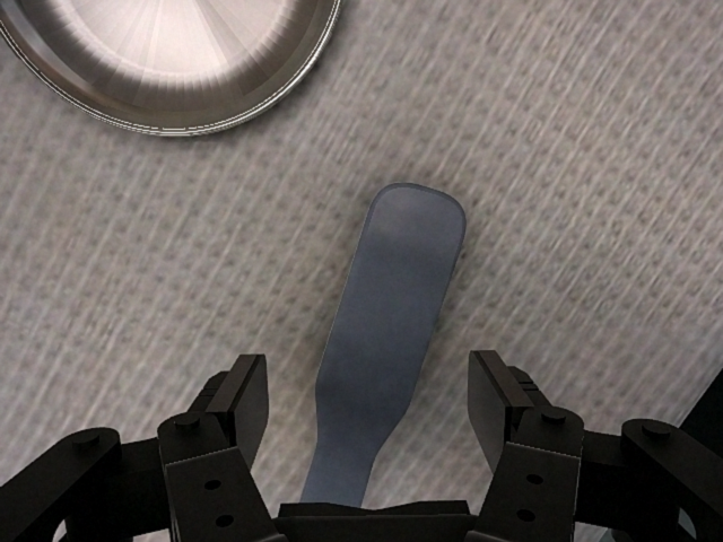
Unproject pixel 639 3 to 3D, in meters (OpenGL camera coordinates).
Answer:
(0.113, 0.108, -0.211)

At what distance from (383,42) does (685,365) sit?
0.656 ft

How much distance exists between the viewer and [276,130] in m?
0.217

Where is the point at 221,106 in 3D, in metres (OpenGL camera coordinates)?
(-0.055, 0.065, -0.206)

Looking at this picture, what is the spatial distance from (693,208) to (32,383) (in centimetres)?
30.6

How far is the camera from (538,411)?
111 mm

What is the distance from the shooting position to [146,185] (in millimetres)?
220

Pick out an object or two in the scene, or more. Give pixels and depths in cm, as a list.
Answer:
- blue-gray utensil (391, 350): 20.5 cm

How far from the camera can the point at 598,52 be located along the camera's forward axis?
0.214 meters

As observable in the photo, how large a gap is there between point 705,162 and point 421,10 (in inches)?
5.42

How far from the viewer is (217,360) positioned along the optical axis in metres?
0.237

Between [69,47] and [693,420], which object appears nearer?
[69,47]

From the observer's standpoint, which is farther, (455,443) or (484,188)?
(455,443)

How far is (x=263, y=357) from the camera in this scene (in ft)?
0.489

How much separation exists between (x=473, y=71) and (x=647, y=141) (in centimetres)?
8.1

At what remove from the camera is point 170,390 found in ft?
0.785

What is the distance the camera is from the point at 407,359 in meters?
0.207

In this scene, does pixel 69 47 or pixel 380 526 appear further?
pixel 69 47
